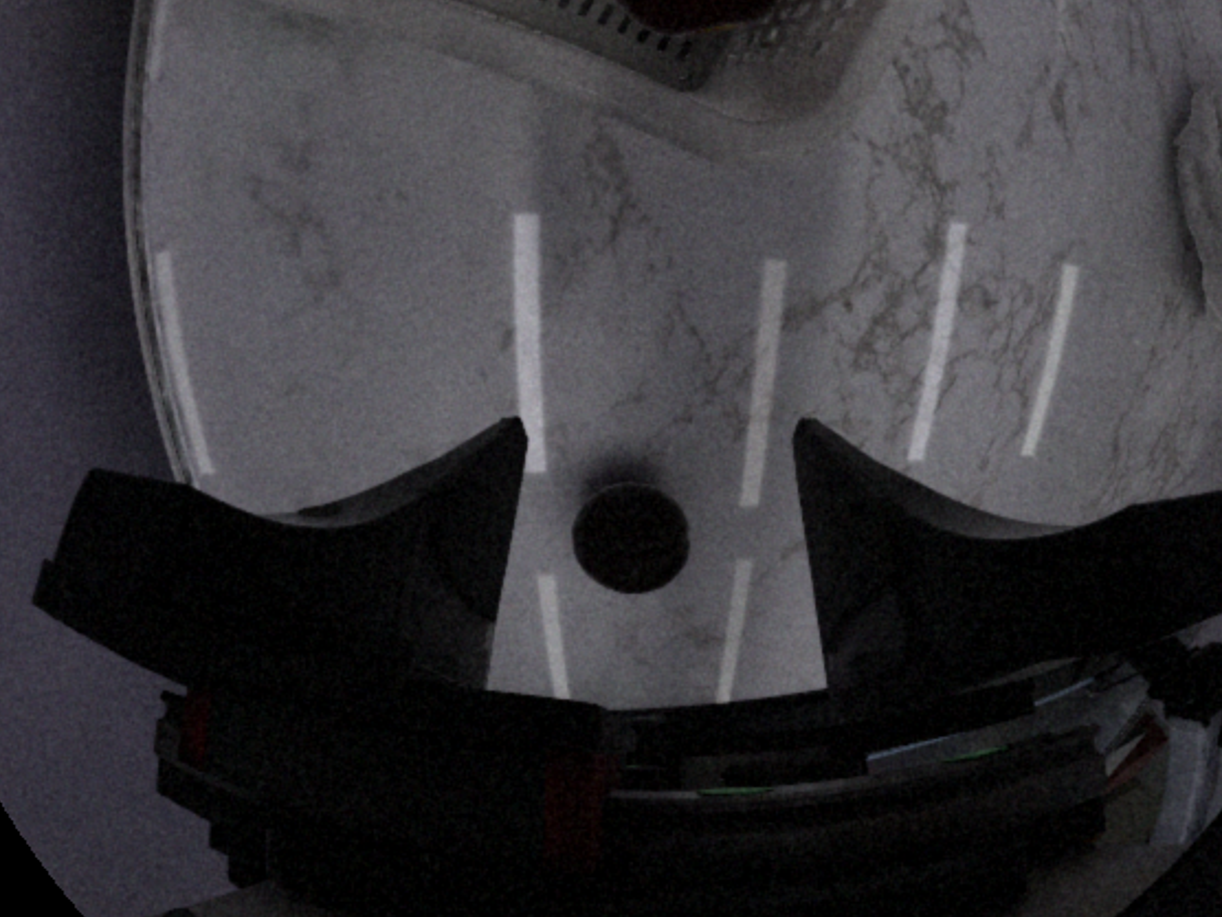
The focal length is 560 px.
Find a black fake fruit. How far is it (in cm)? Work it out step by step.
Position in the image: (631, 546)
Opposite edges: (571, 537), (690, 537)
Span in pixels = 690 − 571 = 119 px
Real span ≈ 5.6 cm
Distance = focal length × real span / span in pixels = 560 × 5.6 / 119 = 26.4 cm
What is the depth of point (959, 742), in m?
0.476
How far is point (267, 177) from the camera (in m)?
0.202
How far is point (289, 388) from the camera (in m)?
0.240
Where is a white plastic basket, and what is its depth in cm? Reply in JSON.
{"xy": [409, 9], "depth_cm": 11.0}
